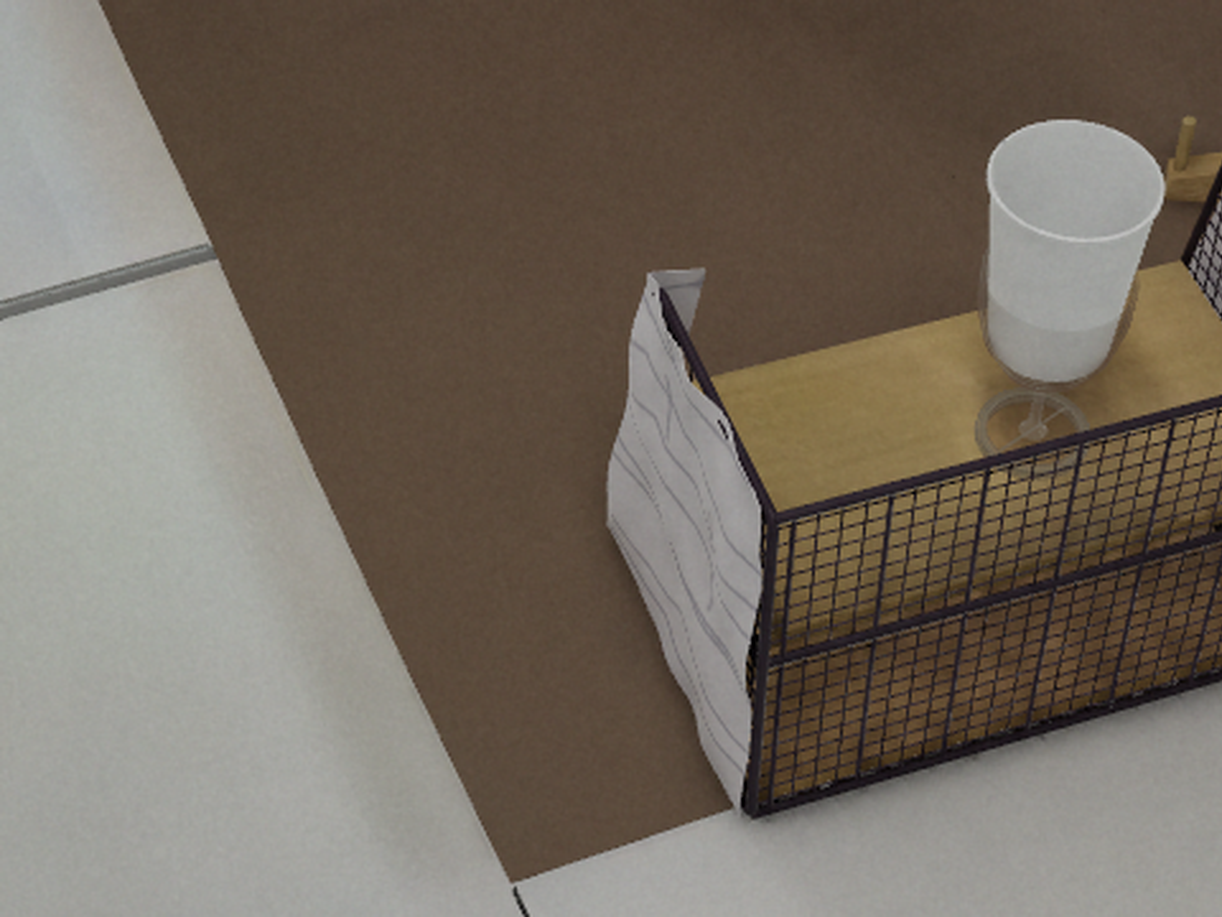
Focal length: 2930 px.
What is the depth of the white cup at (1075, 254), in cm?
132.5
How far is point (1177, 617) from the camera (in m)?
1.50
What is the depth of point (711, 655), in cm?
138.7
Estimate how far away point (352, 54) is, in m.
1.78
